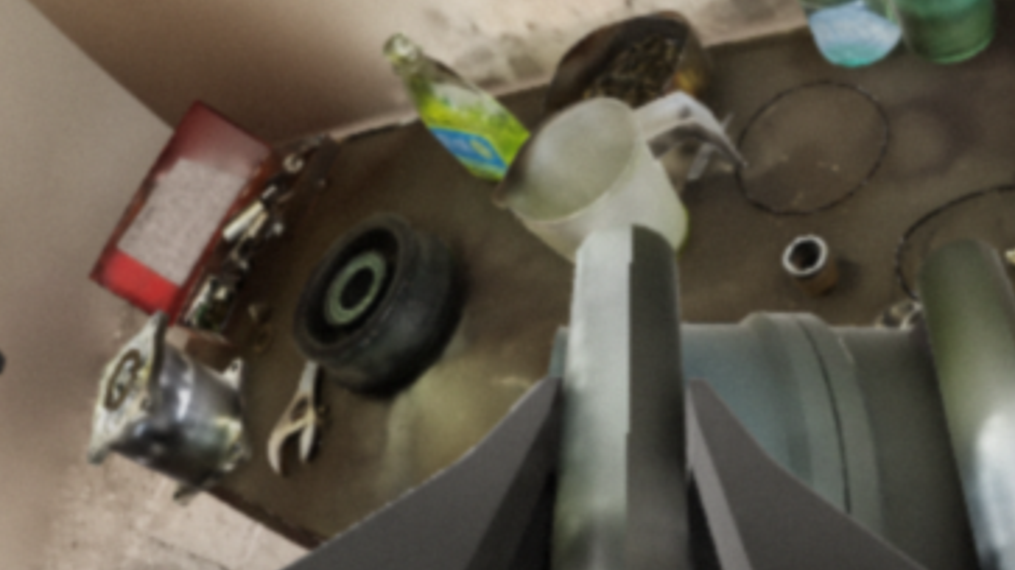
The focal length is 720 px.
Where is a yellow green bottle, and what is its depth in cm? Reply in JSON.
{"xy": [465, 118], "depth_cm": 50.4}
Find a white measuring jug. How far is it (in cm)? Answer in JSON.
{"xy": [594, 155], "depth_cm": 45.6}
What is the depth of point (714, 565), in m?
0.092
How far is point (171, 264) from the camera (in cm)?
73.6
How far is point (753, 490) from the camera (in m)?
0.070
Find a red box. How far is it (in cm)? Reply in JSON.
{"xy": [202, 149], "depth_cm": 79.5}
